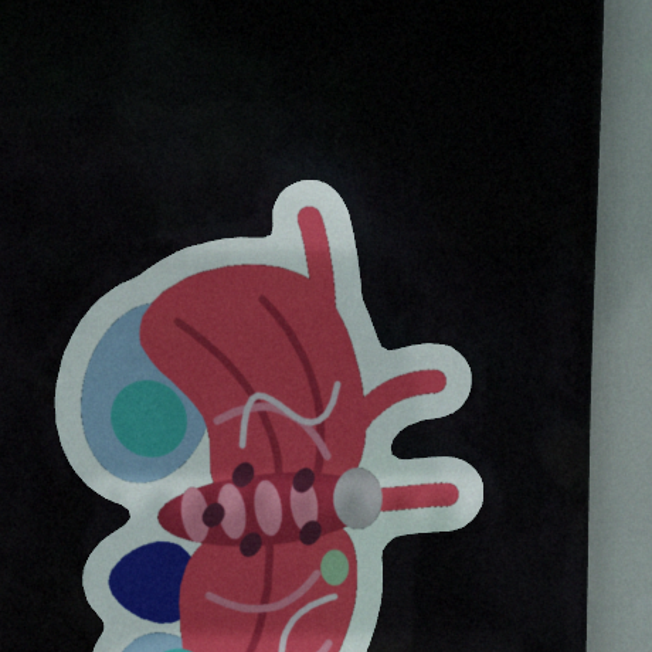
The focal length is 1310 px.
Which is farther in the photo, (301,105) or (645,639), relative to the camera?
(645,639)

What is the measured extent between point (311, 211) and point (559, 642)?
0.04m

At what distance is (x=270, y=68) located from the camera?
0.11 metres

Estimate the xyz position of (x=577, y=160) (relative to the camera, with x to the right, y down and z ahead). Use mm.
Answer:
(21, -14, 111)

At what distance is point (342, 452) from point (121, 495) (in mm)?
19

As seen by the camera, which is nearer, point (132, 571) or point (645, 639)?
point (132, 571)

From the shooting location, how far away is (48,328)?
107 mm

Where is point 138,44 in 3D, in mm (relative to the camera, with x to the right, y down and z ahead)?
(-16, -23, 109)

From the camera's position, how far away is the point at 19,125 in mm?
107

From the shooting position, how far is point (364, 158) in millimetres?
110

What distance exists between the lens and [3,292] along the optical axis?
0.11 meters

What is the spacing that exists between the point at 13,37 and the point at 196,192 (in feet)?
0.07

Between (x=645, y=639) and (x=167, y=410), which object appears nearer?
(x=167, y=410)

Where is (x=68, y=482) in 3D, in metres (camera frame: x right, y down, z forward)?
(-0.021, 0.013, 0.107)

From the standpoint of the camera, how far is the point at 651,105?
0.14 metres

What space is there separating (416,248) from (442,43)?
1.7cm

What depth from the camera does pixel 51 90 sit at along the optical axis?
0.354 feet

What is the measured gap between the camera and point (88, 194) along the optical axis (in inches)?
4.24

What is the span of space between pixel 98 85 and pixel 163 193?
0.01m

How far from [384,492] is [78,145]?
38mm

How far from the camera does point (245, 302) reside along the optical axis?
0.11 meters
